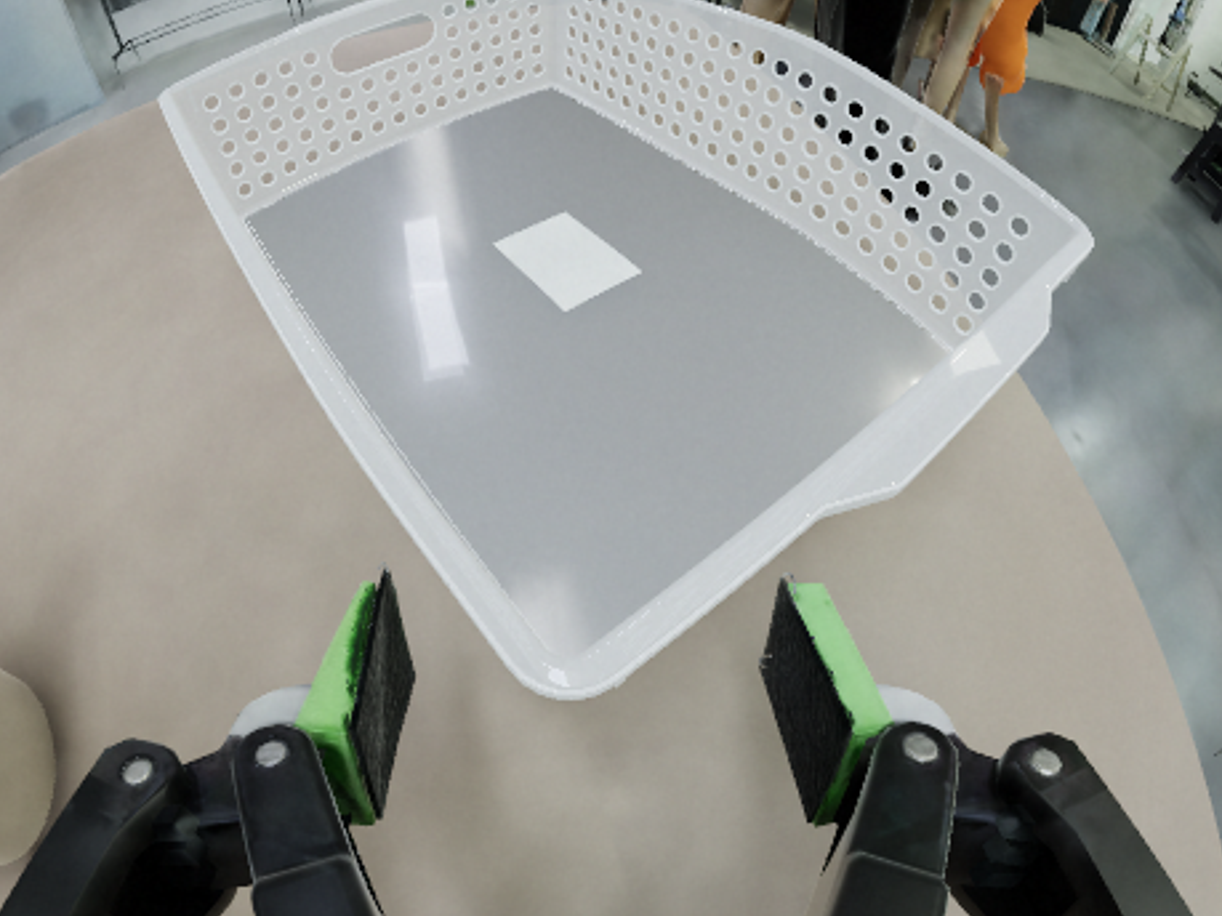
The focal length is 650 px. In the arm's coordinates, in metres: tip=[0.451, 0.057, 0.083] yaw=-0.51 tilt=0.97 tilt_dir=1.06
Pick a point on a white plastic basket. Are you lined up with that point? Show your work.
White plastic basket: at (552, 328)
Where the gripper would land, going straight down: (587, 667)
Gap right in the image: about -0.011 m
Gap up in the image: about 0.115 m
Image right, in the arm's axes = (cos(yaw), sin(yaw)) = (cos(-0.51), sin(-0.51)) = (0.873, -0.488)
Image up, in the arm's axes = (-sin(yaw), cos(yaw)) = (0.488, 0.873)
Move = gap right * image right + gap up * image up = -0.011 * (0.873, -0.488) + 0.115 * (0.488, 0.873) = (0.047, 0.106) m
Goal = tip + move = (0.451, 0.057) + (0.047, 0.106) = (0.498, 0.163) m
Length of the move = sqrt(0.047^2 + 0.106^2) = 0.116 m
Lined up (within 0.02 m)? 0.116 >= 0.02, so no
